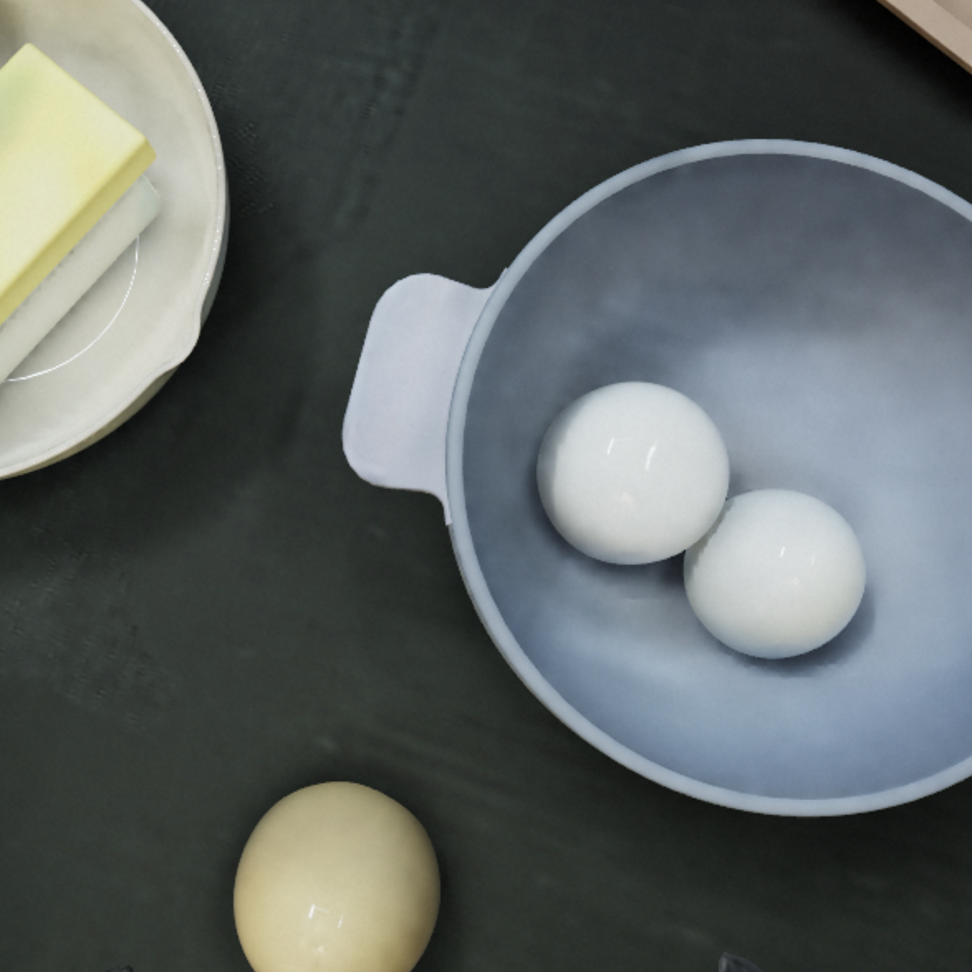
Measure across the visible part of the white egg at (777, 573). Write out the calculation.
Actual size ≈ 3.7 cm
Edge pixels: (723, 642), (830, 506)
Size in the image = √((830 − 723)² + (642 − 506)²) = 173 px
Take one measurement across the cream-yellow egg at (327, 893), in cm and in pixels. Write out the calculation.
Actual size ≈ 4.1 cm
Edge pixels: (243, 851), (427, 943)
Size in the image = √((427 − 243)² + (943 − 851)²) = 206 px
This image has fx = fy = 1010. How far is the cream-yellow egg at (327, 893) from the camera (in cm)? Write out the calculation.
Distance = focal length × actual size / size in the image = 1010 × 4.1 / 206 = 20.1 cm
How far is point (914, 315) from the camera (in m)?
0.211
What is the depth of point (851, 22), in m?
0.247
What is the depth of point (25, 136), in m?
0.203
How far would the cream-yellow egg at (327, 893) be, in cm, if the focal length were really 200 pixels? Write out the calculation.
Distance = focal length × actual size / size in the image = 200 × 4.1 / 206 = 4.0 cm
